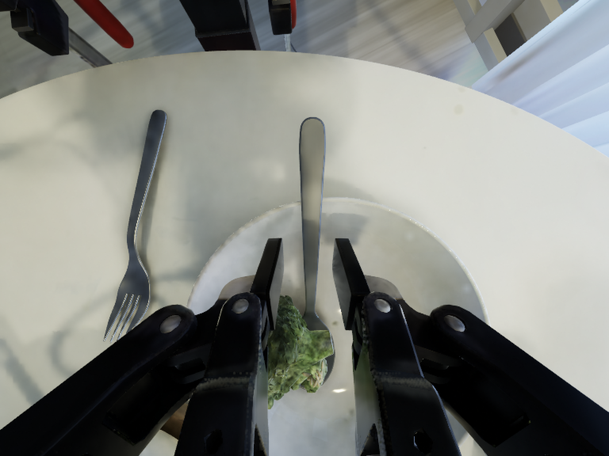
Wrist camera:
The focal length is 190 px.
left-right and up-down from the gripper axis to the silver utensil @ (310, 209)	Right by 0.1 inches / up by 0.7 inches
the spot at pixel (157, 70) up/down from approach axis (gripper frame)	Up by 3.9 inches
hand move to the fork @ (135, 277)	Left by 5.8 inches / down by 2.2 inches / forward by 1.6 inches
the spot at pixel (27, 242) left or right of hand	Left
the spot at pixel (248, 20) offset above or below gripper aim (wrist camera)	Up by 7.3 inches
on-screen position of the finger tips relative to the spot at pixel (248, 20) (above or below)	Below
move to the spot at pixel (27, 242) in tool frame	Left by 9.7 inches / down by 1.3 inches / forward by 2.3 inches
